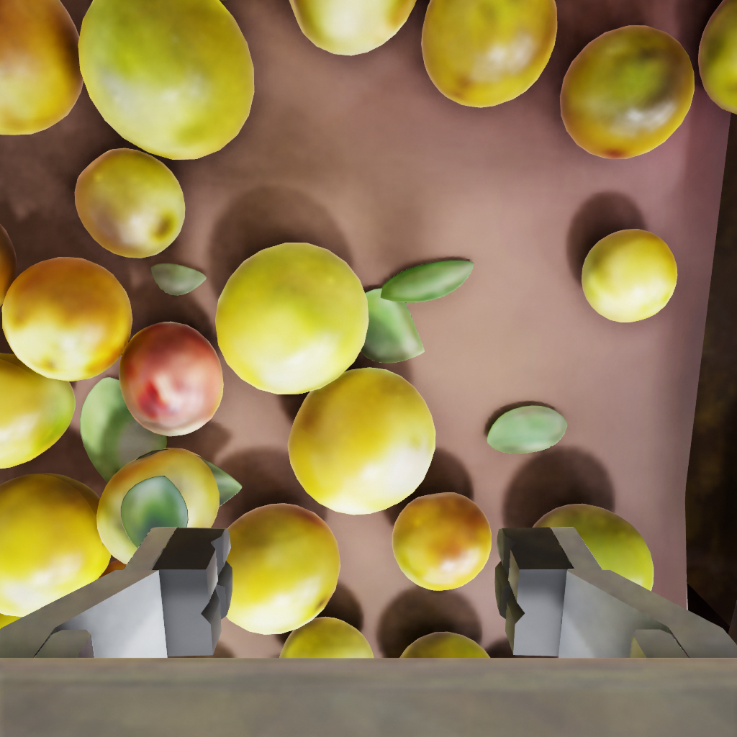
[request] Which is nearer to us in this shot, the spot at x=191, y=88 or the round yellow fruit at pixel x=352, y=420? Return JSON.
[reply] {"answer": "spot at x=191, y=88"}
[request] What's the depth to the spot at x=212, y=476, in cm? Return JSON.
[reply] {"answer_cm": 18.6}
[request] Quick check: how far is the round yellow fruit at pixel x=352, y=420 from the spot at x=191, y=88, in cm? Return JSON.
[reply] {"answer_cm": 9.0}
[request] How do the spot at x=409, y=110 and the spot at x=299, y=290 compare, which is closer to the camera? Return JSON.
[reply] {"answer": "spot at x=299, y=290"}
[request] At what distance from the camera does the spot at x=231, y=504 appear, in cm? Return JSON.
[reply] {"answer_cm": 20.9}
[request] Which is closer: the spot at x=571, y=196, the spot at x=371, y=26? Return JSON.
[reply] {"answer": "spot at x=371, y=26"}
